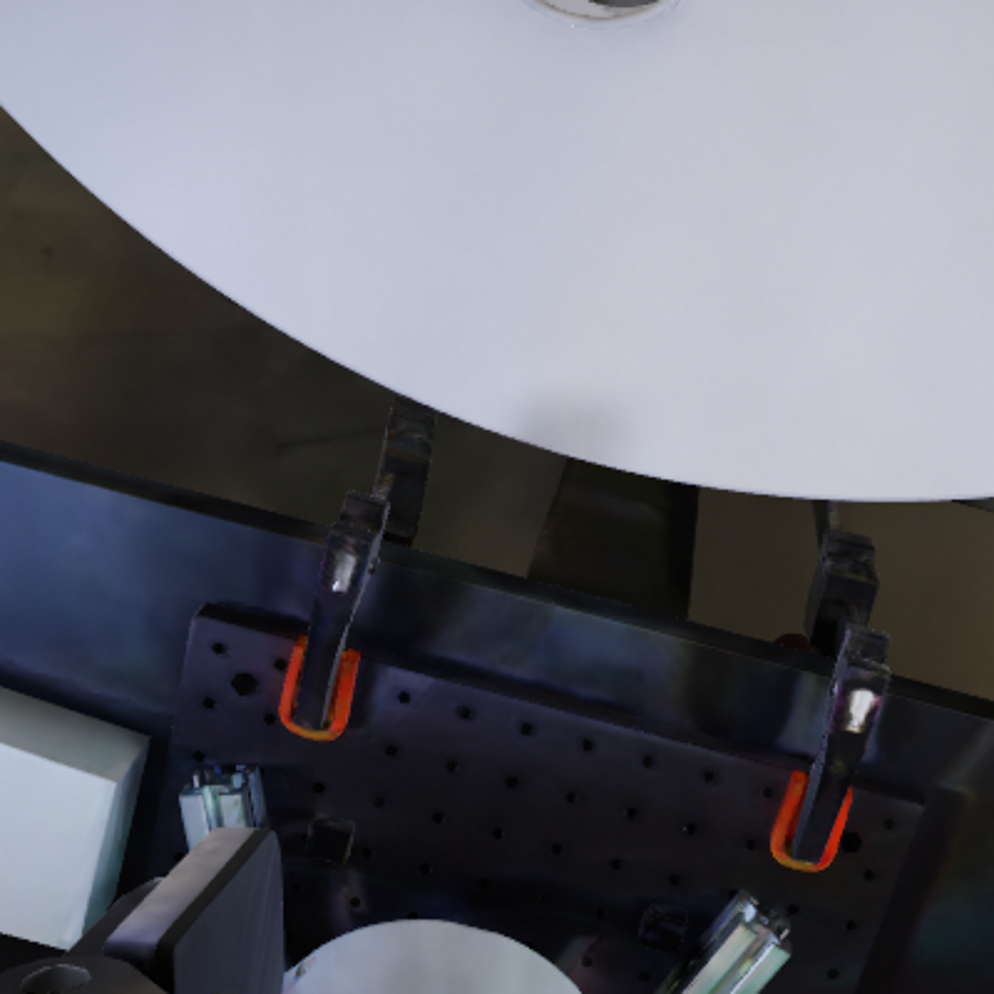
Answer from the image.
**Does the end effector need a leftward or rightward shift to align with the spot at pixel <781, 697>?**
right

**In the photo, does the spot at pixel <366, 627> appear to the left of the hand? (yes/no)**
yes

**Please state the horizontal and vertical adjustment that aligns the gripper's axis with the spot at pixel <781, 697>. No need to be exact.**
5 cm right, then 8 cm down

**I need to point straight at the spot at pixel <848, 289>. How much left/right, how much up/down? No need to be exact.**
8 cm right, then 8 cm up

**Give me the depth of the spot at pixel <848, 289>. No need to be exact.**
roughly 60 cm

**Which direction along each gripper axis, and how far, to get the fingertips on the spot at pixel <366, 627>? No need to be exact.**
12 cm left, then 5 cm down, then 43 cm forward

